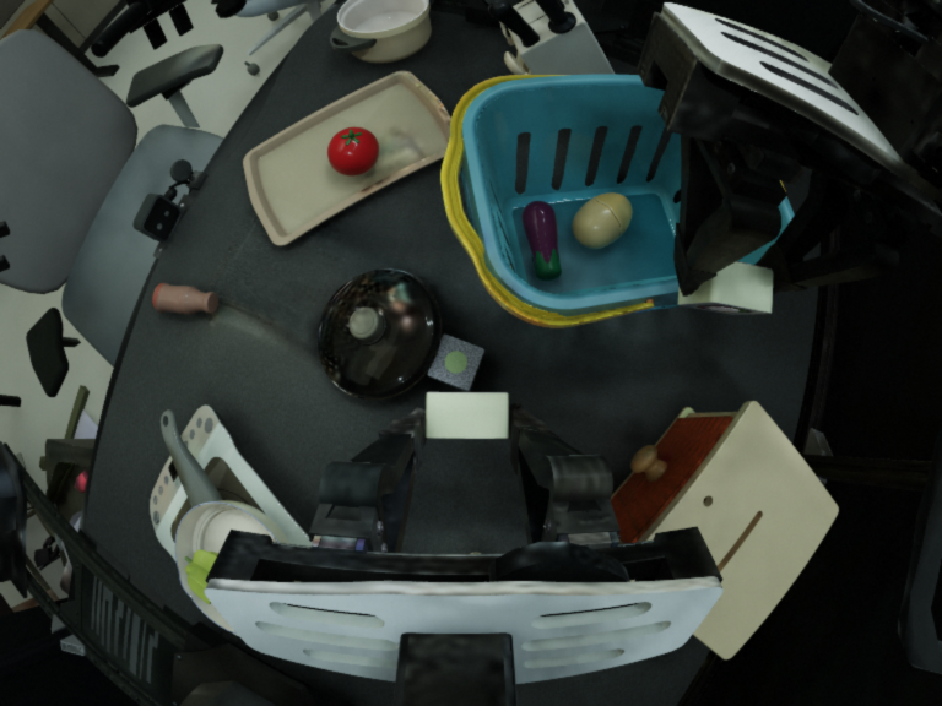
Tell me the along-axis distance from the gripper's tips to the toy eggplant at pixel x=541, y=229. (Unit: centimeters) 18.2 centimeters
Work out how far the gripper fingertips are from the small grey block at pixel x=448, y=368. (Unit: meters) 0.136 meters
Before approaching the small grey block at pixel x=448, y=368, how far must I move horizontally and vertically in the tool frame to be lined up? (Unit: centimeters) 1.6 centimeters to the left and 3.7 centimeters down
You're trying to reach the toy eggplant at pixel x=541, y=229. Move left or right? right
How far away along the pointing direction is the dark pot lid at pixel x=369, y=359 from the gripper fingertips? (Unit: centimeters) 12.9 centimeters
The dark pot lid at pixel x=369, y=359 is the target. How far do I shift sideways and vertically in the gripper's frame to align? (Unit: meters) 0.080 meters to the left and 0.030 meters down
